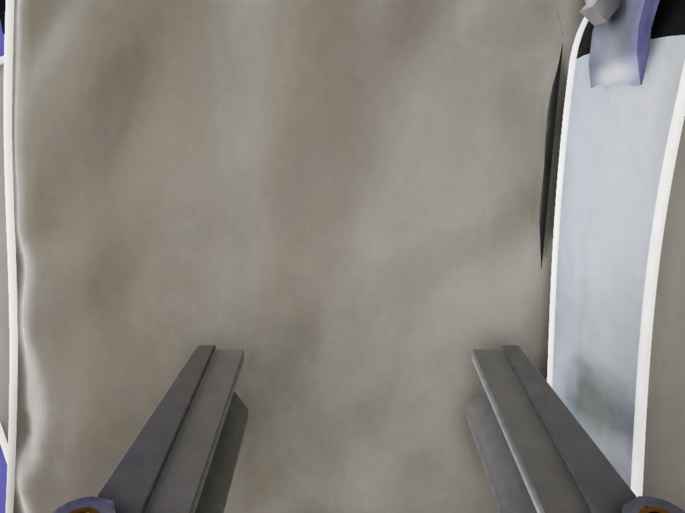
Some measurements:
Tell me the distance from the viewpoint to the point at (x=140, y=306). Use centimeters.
17.4 cm.
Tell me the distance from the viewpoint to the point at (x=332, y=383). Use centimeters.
18.1 cm.
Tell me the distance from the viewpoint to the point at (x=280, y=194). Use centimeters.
17.2 cm.
